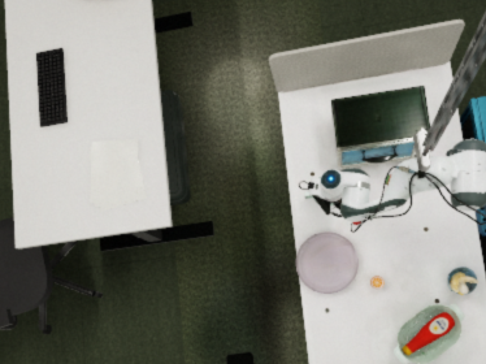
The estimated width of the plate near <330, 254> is 0.9 feet.
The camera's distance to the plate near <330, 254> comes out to 7.1 feet.
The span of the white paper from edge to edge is 0.7 feet.
